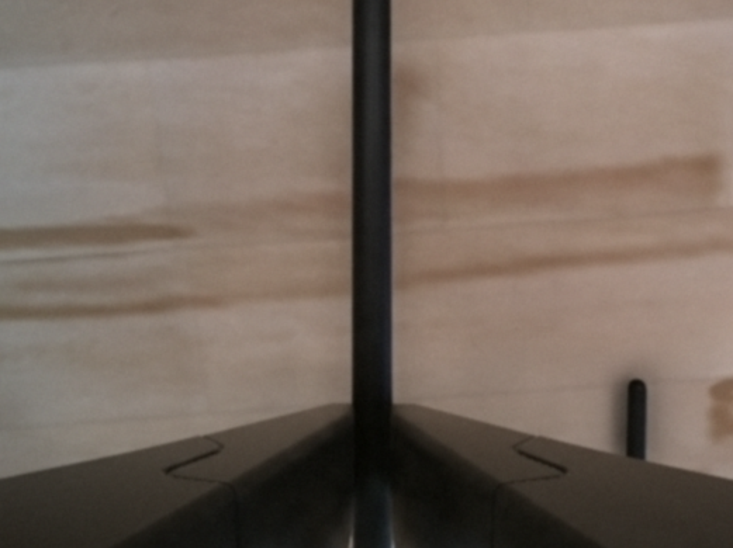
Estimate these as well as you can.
Distance between the spot at pixel (x=594, y=166) and the thin makeup brush at (x=633, y=392) please
Approx. 57 millimetres

Guess how far the spot at pixel (x=691, y=440) is from the lens.
Approx. 137 millimetres

quick check: the spot at pixel (x=113, y=513) or the thin makeup brush at (x=633, y=392) closer to cam?
The spot at pixel (x=113, y=513)

what is distance between the spot at pixel (x=348, y=441) and the spot at pixel (x=501, y=384)
Approx. 77 millimetres

Work out how far the spot at pixel (x=296, y=477) is from the camera's viewpoint.
Approx. 43 millimetres

Let me check the distance from the spot at pixel (x=3, y=106) to the spot at pixel (x=691, y=440).
Approx. 189 millimetres

Between the spot at pixel (x=296, y=477) and the spot at pixel (x=113, y=513), what's the distance?
Approx. 20 millimetres

Compute the depth of the spot at pixel (x=348, y=441) in camera coordinates.
Approx. 67 millimetres

